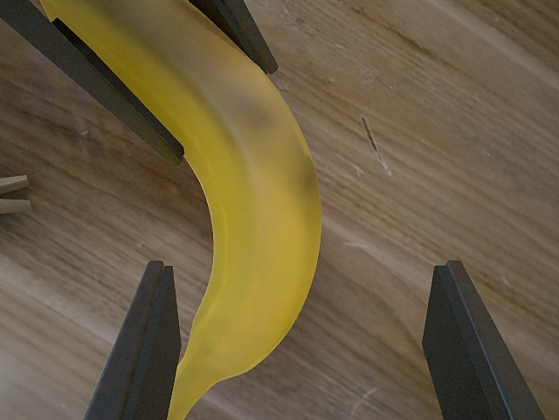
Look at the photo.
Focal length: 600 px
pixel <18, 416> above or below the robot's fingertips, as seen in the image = below
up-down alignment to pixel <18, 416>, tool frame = down: 98mm
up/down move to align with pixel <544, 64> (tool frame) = down: 15mm
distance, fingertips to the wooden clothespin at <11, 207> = 169mm
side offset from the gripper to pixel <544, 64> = right: 171mm
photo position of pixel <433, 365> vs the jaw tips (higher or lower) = lower
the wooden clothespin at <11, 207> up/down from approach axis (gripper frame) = down: 31mm
